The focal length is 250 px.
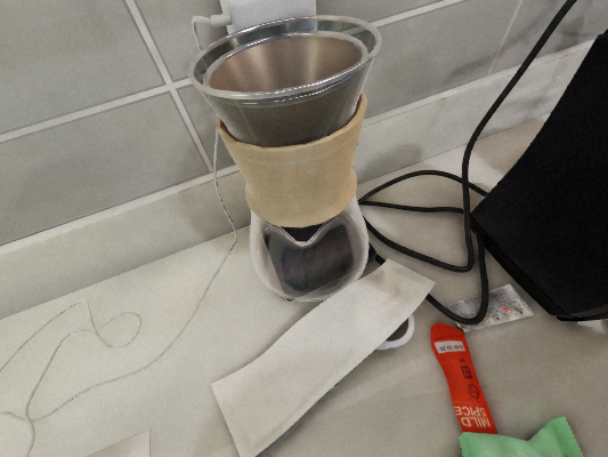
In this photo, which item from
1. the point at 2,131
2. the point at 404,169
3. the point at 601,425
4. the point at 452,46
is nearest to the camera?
the point at 2,131

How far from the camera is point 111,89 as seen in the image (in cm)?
20.8

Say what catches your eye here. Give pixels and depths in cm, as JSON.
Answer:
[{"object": "glass coffee maker", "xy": [306, 270], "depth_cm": 23.2}, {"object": "tan cylinder", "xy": [318, 190], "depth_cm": 17.5}, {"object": "long red packet", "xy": [459, 383], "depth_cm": 23.8}, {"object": "small grey printed packet", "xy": [505, 301], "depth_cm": 28.4}, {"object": "steel filter", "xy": [284, 95], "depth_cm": 11.2}, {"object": "white napkin", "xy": [308, 352], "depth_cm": 24.8}]

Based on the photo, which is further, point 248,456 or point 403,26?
point 403,26

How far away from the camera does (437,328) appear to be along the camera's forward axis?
271mm

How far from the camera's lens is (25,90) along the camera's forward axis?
18.6cm

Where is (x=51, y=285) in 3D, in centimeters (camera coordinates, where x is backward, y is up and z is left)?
(-31.4, -7.6, 34.0)

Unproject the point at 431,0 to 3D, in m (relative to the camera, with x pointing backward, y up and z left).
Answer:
(-0.267, 0.232, -0.128)

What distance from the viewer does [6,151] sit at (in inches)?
8.14

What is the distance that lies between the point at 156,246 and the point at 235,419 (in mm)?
235

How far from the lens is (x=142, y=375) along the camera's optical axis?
267mm

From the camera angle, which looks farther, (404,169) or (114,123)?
(404,169)

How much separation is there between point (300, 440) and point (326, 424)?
2.7 centimetres

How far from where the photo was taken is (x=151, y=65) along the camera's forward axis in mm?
208

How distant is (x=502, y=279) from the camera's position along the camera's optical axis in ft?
0.996

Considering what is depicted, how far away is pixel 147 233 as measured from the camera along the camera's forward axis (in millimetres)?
317

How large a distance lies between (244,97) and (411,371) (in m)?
0.277

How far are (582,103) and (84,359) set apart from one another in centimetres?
53.2
